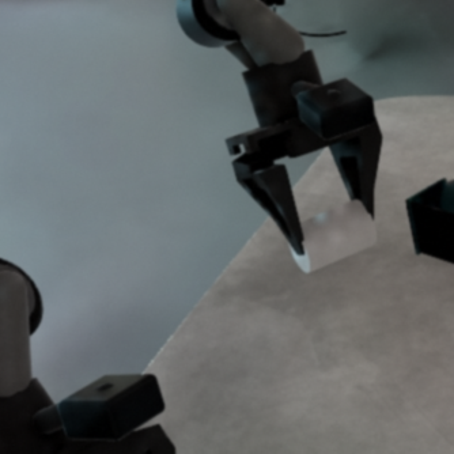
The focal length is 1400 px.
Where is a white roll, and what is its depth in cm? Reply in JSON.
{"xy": [330, 231], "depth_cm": 107.0}
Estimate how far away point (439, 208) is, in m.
1.10
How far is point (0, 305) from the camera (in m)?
0.82
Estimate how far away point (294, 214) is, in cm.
105.2
